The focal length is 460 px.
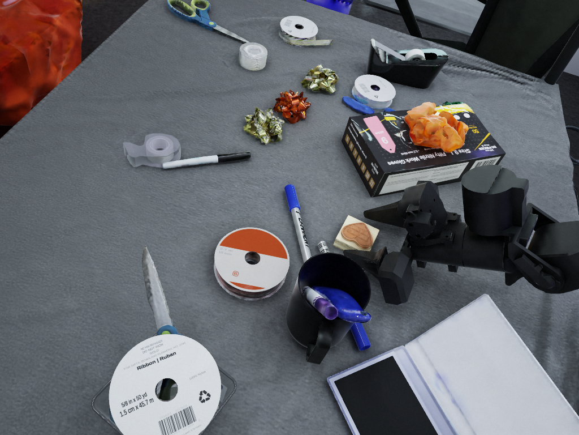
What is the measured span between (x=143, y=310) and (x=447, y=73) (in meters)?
0.808

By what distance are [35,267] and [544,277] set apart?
595mm

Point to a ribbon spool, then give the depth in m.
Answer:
(168, 360), 0.427 m

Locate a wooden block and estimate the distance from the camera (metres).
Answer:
(355, 234), 0.653 metres

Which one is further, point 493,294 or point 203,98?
point 203,98

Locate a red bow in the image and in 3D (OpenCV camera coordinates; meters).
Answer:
(289, 100), at (0.001, -0.205, 0.803)

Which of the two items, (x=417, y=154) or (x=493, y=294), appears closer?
(x=493, y=294)

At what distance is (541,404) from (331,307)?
0.862ft

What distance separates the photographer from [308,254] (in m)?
0.633

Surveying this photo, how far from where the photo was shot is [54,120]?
718 millimetres

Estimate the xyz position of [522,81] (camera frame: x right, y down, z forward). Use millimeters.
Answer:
(519, -301, 1016)

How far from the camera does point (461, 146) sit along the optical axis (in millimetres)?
733

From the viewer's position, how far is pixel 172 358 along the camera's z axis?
0.428 m

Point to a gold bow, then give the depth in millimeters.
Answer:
[259,127], 758 millimeters

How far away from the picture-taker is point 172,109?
78.2cm

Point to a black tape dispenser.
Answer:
[401, 71]

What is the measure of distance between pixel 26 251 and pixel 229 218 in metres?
0.262

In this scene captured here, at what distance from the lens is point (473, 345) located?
1.788 ft

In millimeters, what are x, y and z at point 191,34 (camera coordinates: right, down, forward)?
(-199, -370, 925)

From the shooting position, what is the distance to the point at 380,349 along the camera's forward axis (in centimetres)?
58.0

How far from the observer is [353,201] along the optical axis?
724 mm

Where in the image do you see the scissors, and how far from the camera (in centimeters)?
(164, 324), 46.1 centimeters

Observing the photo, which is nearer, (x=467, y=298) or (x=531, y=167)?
(x=467, y=298)
